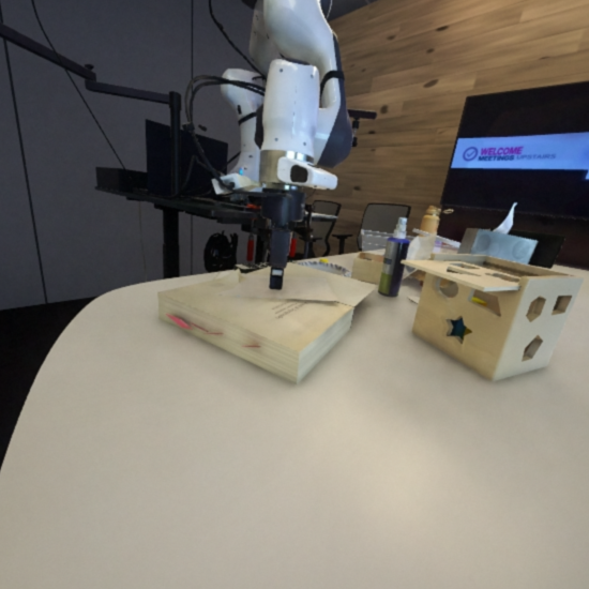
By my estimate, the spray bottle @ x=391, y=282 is 0.616 m from the camera.
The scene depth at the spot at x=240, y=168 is 0.894 m.
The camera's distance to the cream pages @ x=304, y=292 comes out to 0.459 m.
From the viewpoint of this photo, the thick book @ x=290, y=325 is 0.341 m away.
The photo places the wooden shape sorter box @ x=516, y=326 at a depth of 0.323 m.
